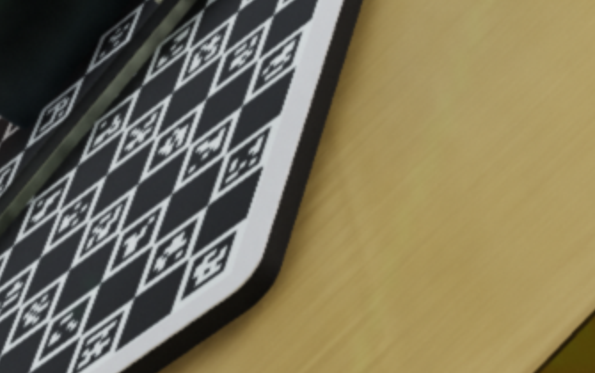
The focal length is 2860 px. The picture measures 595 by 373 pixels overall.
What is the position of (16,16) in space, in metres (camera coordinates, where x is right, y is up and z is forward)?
(-0.083, 0.050, 0.852)

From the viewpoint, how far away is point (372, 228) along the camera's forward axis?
24.38 inches

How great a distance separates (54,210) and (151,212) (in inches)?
2.86

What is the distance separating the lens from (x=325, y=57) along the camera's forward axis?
0.699 meters

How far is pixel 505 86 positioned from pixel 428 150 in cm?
2.3

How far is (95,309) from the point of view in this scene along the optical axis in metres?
0.703

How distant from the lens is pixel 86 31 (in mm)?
861

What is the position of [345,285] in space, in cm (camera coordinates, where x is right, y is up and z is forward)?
(1.0, -2.1, 60.9)

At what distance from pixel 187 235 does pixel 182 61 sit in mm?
110

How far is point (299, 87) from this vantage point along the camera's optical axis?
2.285 feet

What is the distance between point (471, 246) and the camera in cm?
57.3

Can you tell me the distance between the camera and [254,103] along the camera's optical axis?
714 mm

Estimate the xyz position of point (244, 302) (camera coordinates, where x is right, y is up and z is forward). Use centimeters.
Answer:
(-1.2, -2.6, 64.0)

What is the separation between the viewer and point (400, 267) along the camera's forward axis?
0.593 m

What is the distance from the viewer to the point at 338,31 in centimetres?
70.9
